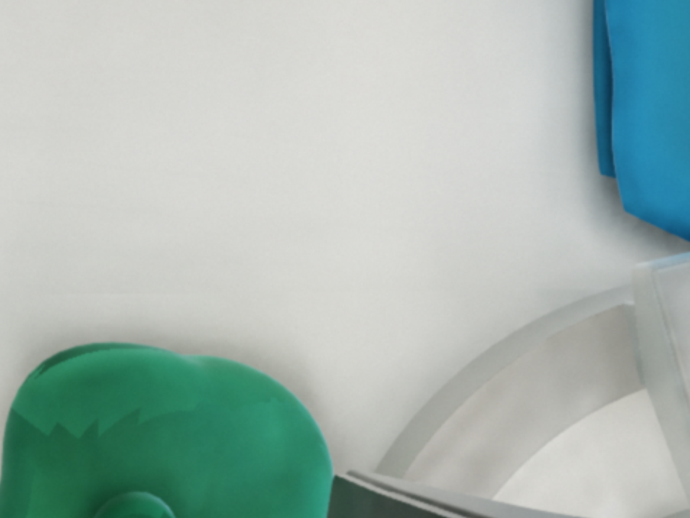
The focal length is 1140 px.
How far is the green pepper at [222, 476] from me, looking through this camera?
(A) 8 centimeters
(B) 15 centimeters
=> (B) 15 centimeters
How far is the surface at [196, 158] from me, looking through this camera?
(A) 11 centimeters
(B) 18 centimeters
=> (B) 18 centimeters
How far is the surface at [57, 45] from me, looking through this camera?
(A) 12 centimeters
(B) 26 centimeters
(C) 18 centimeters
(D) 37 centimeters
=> (C) 18 centimeters
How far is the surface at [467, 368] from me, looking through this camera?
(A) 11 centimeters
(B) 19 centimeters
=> (B) 19 centimeters
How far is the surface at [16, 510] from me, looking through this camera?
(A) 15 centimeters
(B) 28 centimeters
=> (A) 15 centimeters
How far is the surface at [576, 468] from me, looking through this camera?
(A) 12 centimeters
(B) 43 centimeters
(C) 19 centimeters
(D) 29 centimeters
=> (C) 19 centimeters
